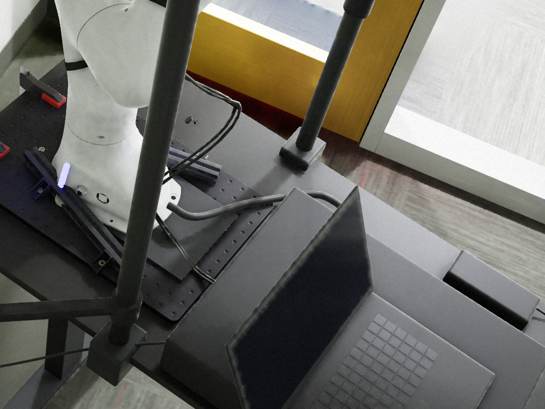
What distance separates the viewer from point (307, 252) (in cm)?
142.6

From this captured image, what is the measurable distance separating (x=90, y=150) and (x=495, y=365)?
719 mm

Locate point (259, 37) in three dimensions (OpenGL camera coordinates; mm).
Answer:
(-36, 479, -3000)

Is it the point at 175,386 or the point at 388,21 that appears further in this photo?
the point at 388,21

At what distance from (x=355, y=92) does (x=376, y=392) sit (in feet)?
5.287

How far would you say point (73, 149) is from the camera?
1669mm

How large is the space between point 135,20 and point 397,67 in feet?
5.088

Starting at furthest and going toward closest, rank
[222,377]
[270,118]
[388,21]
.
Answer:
[270,118]
[388,21]
[222,377]

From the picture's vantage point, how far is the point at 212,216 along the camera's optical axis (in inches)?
68.27

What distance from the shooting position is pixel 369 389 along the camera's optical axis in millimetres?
1541

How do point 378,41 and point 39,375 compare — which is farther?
point 378,41

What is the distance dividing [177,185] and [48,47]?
1.499 metres

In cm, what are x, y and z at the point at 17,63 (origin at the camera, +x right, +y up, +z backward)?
(-74.8, 41.3, -306.7)

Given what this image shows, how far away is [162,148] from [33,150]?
61.0 cm

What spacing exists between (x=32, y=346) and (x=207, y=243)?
0.980 m

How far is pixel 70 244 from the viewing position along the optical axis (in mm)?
1689

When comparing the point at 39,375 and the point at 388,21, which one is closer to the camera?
the point at 39,375

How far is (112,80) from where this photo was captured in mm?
1446

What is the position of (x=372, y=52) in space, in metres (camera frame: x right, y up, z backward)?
(0.277, 0.421, -2.903)

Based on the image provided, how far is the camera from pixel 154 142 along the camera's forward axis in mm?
1194

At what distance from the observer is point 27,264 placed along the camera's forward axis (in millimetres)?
1663

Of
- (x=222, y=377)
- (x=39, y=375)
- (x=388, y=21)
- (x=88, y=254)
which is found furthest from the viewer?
(x=388, y=21)

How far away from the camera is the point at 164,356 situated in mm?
1572
